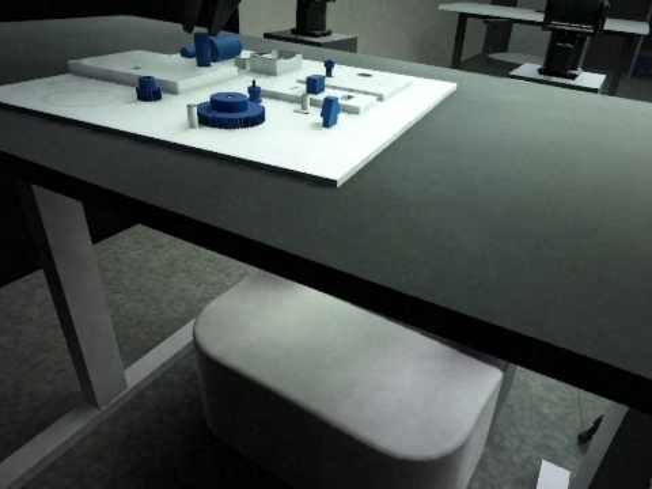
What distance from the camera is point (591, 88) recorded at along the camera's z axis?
0.710 m

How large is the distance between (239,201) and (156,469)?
3.228 ft

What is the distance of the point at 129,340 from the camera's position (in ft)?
4.746

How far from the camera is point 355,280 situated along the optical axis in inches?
10.30

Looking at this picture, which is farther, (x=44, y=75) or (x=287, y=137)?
(x=44, y=75)

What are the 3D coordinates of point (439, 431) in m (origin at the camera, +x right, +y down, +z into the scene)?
(0.200, 0.329, 0.834)

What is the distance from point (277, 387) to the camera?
91.5 centimetres

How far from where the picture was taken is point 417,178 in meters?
0.365

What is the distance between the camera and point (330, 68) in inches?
22.96

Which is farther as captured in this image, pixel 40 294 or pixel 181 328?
pixel 40 294

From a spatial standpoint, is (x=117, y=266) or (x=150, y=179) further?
(x=117, y=266)

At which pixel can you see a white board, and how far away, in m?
(295, 152), 0.383 m

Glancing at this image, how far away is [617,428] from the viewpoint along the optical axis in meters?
0.498

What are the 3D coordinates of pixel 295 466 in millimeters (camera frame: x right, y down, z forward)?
(-59, 444, 975)

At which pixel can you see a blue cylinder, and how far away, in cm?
[200,48], 56.1 cm

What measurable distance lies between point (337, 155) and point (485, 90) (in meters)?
0.361

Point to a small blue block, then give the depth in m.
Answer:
[329, 105], 0.432 m

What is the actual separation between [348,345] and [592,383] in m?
0.819

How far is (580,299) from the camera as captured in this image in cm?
23.6

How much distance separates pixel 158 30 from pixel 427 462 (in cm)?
90.3
